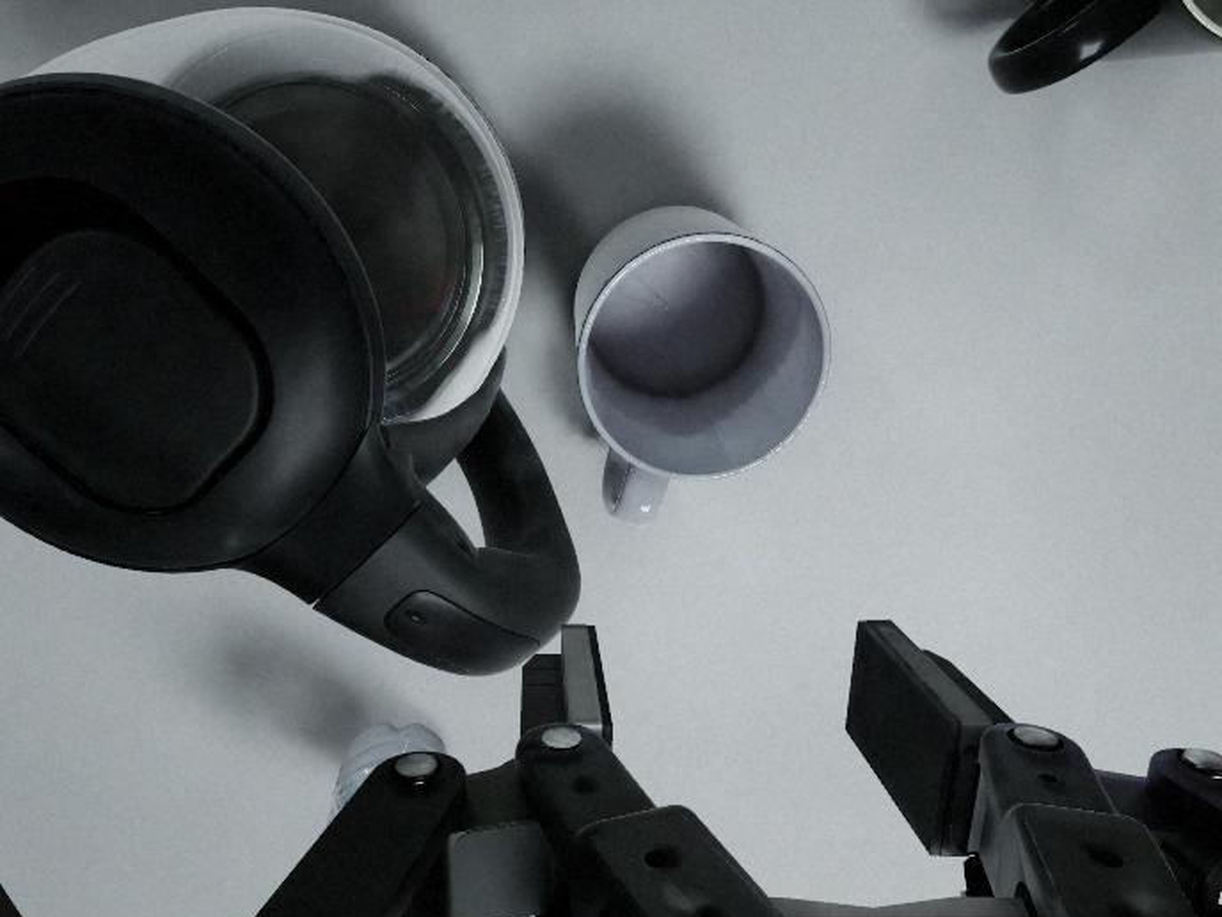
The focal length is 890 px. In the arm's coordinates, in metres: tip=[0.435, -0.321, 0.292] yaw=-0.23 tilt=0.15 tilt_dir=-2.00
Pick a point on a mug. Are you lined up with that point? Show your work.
Mug: pixel (674, 338)
Where the gripper would land: (627, 342)
Gap right in the picture ≈ 0.020 m
Gap up in the picture ≈ 0.002 m
Picture right, in the arm's axes = (cos(yaw), sin(yaw)) = (cos(-0.23), sin(-0.23)) = (0.974, -0.228)
Picture up, in the arm's axes = (-sin(yaw), cos(yaw)) = (0.228, 0.974)
Move = gap right · picture right + gap up · picture up = 0.020 · (0.974, -0.228) + 0.002 · (0.228, 0.974) = (0.020, -0.003) m
Goal = tip + move = (0.435, -0.321) + (0.020, -0.003) = (0.455, -0.324) m
Length of the move = √(0.020² + (-0.003)²) = 0.02022 m
Lined up (within 0.02 m)? 0.02022 ≥ 0.02, so no
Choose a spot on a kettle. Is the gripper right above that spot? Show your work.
Kettle: pixel (80, 253)
Where the gripper would land: (627, 342)
Gap right in the picture ≈ -0.127 m
Gap up in the picture ≈ 0.068 m
Picture right, in the arm's axes = (cos(yaw), sin(yaw)) = (cos(-0.23), sin(-0.23)) = (0.974, -0.228)
Picture up, in the arm's axes = (-sin(yaw), cos(yaw)) = (0.228, 0.974)
Move = gap right · picture right + gap up · picture up = -0.127 · (0.974, -0.228) + 0.068 · (0.228, 0.974) = (-0.108, 0.095) m
Goal = tip + move = (0.435, -0.321) + (-0.108, 0.095) = (0.327, -0.226) m
Length of the move = √((-0.108)² + 0.095²) = 0.144 m
Lined up (within 0.02 m)? 0.144 ≥ 0.02, so no
